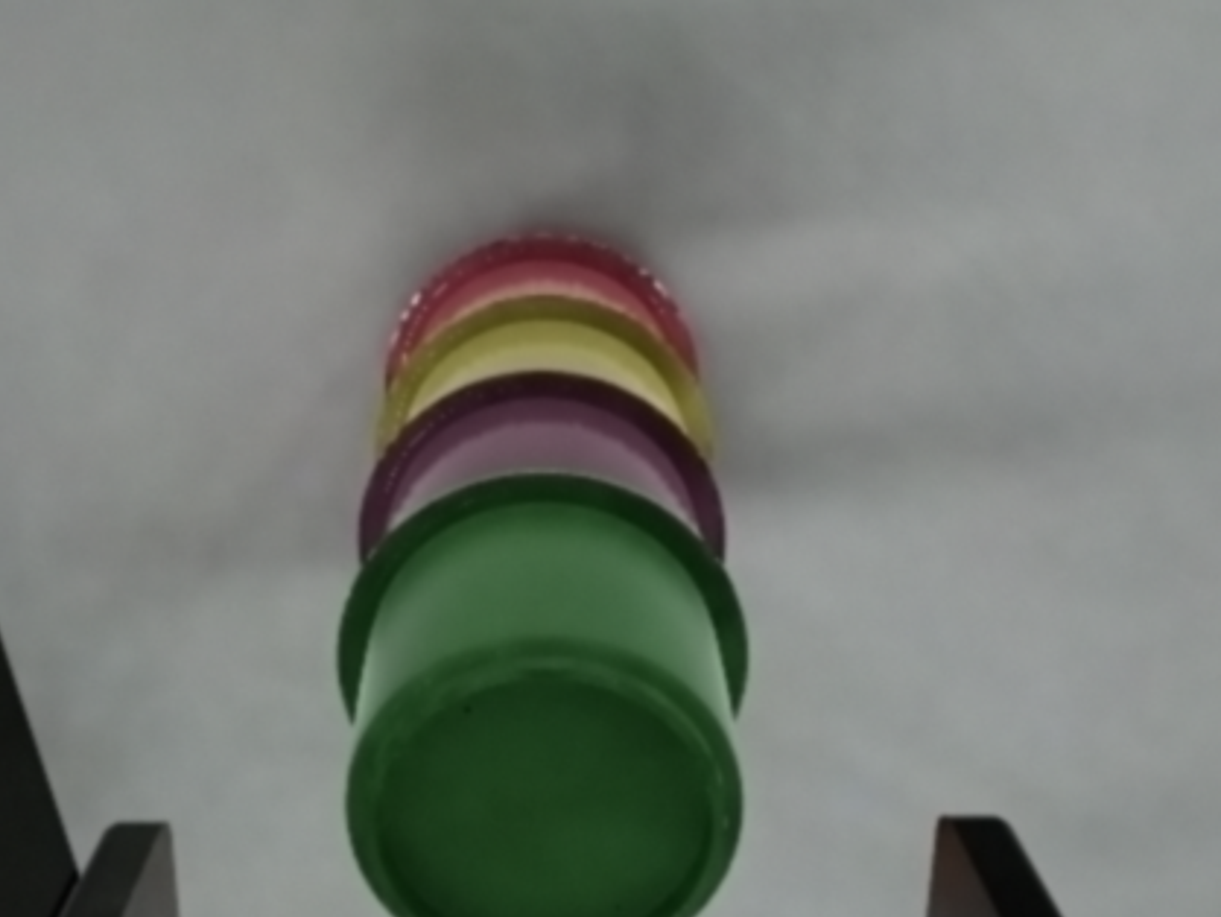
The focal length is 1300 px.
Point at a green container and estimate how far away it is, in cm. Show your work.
Pixel: (588, 845)
Edges: (354, 724), (733, 724)
Span in the image = 733 - 354 = 379 px
Physical span: about 4.1 cm
Distance = focal length * physical span / span in the image = 1300 * 4.1 / 379 = 14.1 cm
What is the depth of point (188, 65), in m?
0.269
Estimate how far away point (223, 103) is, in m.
0.271
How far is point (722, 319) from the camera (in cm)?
28.4
